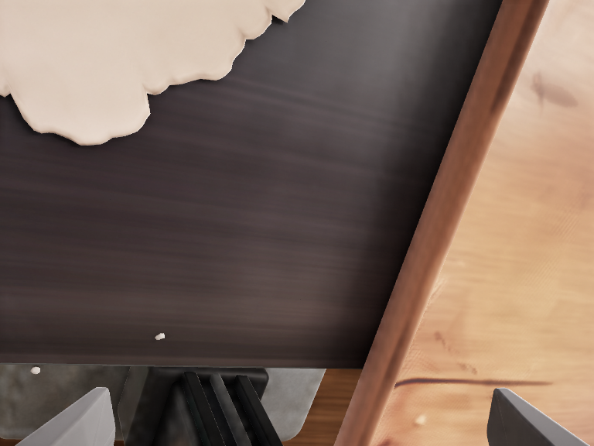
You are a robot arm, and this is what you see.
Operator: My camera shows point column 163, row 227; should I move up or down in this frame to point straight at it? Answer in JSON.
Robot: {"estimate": "up"}
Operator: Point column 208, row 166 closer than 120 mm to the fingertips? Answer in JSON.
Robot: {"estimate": true}
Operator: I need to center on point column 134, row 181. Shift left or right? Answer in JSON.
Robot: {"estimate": "left"}
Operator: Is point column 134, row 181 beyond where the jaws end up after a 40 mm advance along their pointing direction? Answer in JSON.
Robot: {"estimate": true}
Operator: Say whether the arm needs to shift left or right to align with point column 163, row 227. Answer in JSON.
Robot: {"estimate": "left"}
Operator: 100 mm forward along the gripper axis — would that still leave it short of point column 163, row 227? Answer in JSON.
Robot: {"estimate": false}
